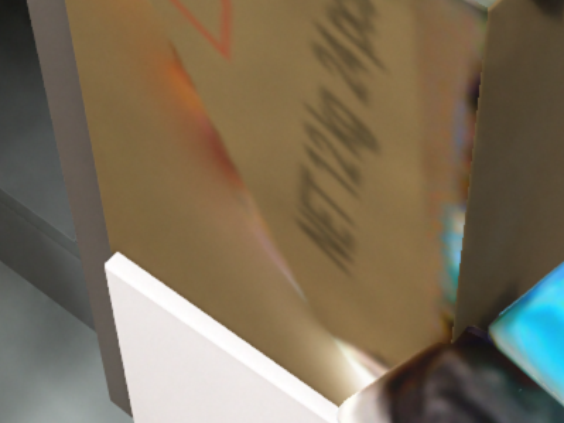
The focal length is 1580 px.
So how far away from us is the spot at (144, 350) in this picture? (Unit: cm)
approx. 100.0 centimeters
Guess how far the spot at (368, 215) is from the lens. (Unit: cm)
approx. 73.4 centimeters
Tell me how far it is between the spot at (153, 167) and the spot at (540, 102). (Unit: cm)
approx. 25.2 centimeters
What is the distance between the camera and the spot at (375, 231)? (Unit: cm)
approx. 73.9 centimeters
